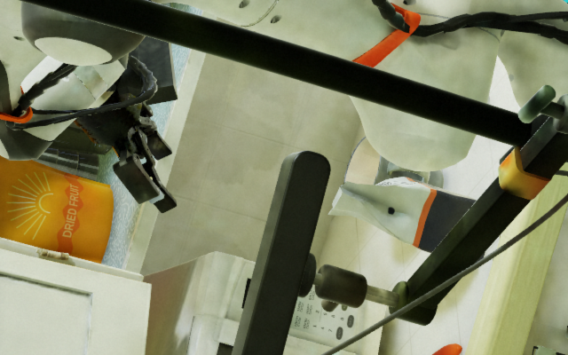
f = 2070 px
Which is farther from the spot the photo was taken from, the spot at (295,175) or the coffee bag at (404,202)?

the coffee bag at (404,202)

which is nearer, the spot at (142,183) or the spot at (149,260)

the spot at (142,183)

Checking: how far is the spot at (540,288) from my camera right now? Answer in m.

2.38 m

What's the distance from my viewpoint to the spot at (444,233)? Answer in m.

2.42 m

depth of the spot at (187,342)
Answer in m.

2.51 m

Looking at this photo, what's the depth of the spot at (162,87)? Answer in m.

2.24 m

